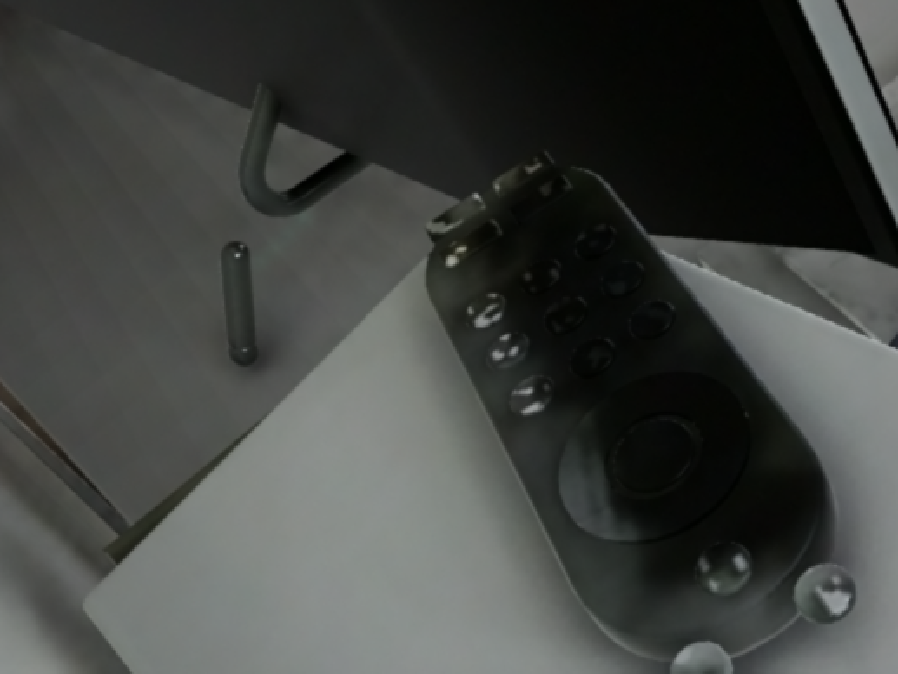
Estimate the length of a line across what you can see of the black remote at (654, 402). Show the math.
Actual size ≈ 3.8 cm
Opposite edges: (516, 472), (744, 357)
Size in pixels = √((744 − 516)² + (472 − 357)²) = 255 px
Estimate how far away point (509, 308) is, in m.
0.23
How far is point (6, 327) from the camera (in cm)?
63.7
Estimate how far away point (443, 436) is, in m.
0.24
